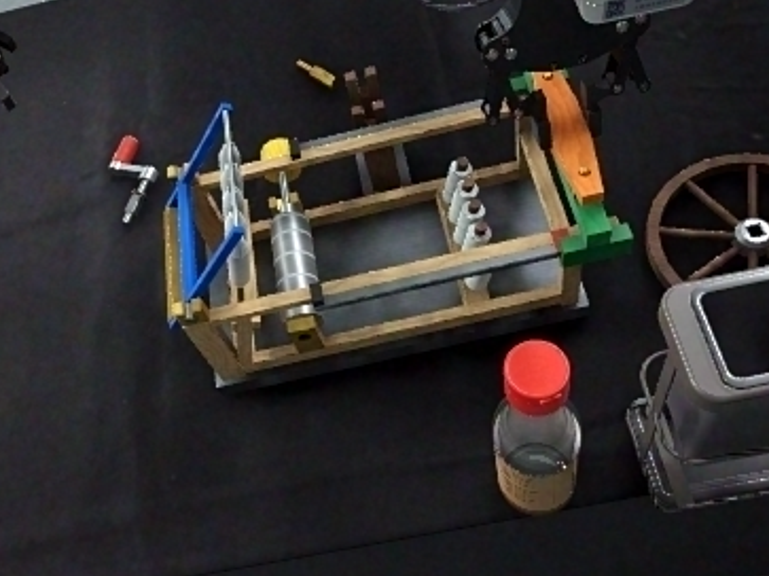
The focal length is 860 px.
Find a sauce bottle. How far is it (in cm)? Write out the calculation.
Pixel: (547, 477)
Edge pixels: (492, 428), (582, 428)
Apparent span = 582 - 492 = 90 px
Real span ≈ 4.6 cm
Depth = focal length * real span / apparent span = 860 * 4.6 / 90 = 44.0 cm
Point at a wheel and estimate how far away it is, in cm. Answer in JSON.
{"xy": [755, 238], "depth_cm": 56.6}
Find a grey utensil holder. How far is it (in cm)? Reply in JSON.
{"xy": [683, 318], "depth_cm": 38.1}
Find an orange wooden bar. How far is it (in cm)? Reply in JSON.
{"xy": [566, 140], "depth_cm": 49.7}
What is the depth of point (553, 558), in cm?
62.4
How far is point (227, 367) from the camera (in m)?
0.575
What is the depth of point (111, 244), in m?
0.694
